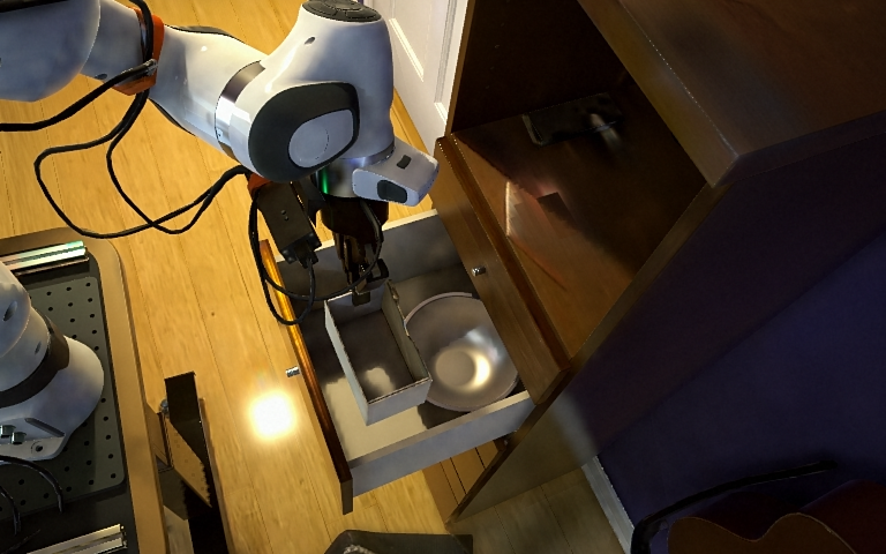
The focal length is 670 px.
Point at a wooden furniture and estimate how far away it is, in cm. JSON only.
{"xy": [533, 356], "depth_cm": 80.1}
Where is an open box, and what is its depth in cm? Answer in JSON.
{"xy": [360, 334], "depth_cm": 86.8}
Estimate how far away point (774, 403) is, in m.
1.061
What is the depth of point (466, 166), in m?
0.858
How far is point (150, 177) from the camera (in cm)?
209.7
